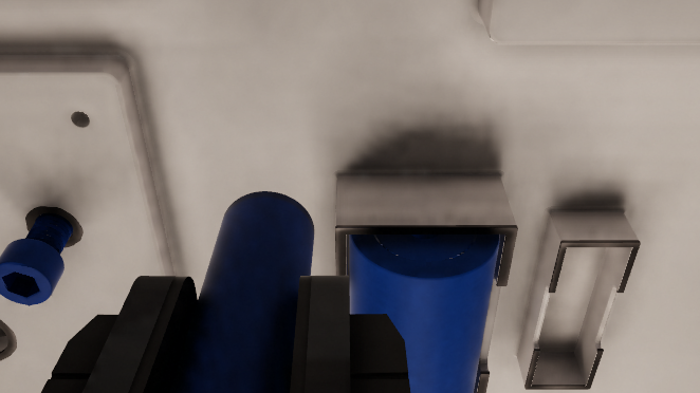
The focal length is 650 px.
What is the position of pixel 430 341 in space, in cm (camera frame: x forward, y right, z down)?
(14.0, 1.8, 3.2)

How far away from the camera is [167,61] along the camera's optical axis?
0.14 metres

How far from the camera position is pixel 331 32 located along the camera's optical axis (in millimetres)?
134

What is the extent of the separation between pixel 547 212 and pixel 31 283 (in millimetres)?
122

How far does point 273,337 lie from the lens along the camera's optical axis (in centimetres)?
8.2

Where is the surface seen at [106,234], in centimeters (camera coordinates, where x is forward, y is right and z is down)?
(15.5, -5.8, 0.9)

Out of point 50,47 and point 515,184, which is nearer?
point 50,47

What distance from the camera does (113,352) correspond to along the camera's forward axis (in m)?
0.07

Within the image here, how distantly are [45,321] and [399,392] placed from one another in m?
0.13

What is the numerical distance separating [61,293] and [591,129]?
136mm

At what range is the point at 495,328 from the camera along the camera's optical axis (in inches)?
7.30

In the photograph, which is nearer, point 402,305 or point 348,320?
point 348,320

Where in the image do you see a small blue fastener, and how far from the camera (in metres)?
(22, 262), 0.135 metres

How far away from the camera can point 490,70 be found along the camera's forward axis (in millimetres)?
138

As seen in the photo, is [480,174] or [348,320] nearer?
[348,320]

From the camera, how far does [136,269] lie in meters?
0.16

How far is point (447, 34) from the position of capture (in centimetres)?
13.4

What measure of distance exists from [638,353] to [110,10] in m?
0.17
